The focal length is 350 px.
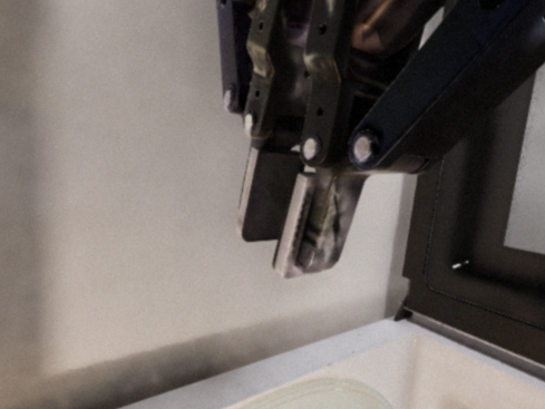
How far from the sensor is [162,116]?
17.8 cm

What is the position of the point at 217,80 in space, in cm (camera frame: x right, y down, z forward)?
(-2.8, -6.4, 19.2)

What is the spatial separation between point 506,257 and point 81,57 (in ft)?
0.889

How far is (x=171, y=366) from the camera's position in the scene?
0.197 m

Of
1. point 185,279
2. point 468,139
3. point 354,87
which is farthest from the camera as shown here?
point 468,139

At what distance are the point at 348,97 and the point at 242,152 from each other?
0.380ft

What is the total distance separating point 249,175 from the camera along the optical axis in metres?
0.132

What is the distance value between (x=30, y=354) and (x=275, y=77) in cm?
15.6

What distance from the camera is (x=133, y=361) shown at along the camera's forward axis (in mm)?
185

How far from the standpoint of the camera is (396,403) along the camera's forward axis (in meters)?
0.260

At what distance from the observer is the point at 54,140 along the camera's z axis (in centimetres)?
15.6

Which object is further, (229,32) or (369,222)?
(369,222)

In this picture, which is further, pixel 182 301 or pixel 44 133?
pixel 182 301

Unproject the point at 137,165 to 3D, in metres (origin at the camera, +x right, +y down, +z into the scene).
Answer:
(-0.063, -0.018, 0.175)

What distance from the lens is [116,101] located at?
16.7cm

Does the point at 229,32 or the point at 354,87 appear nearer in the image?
the point at 354,87

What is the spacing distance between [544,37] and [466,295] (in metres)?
0.215

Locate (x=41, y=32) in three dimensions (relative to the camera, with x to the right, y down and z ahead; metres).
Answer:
(-0.089, -0.066, 0.150)

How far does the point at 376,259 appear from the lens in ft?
0.942

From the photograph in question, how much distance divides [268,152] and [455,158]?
18.5cm

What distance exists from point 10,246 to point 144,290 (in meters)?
0.058

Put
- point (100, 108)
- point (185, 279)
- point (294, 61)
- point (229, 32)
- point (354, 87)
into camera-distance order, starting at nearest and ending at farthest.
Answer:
1. point (354, 87)
2. point (294, 61)
3. point (229, 32)
4. point (100, 108)
5. point (185, 279)

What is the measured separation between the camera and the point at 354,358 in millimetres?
223
